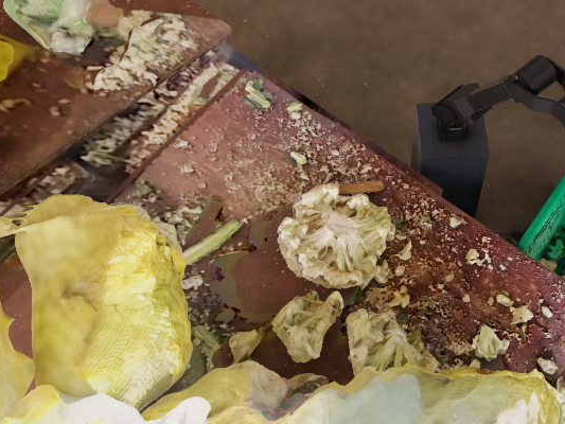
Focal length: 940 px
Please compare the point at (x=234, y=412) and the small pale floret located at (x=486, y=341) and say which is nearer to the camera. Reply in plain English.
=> Of the small pale floret located at (x=486, y=341) and the point at (x=234, y=412), the one nearer the lens is the point at (x=234, y=412).
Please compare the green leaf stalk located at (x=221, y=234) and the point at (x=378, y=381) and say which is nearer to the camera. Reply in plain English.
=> Of the point at (x=378, y=381) and the green leaf stalk located at (x=221, y=234), the one nearer the lens is the point at (x=378, y=381).
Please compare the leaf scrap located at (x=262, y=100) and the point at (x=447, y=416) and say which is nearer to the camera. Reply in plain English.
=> Of the point at (x=447, y=416) and the leaf scrap located at (x=262, y=100), the one nearer the lens is the point at (x=447, y=416).
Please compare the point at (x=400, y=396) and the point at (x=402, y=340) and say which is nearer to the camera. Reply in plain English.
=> Of the point at (x=402, y=340) and the point at (x=400, y=396), the one nearer the lens is the point at (x=400, y=396).
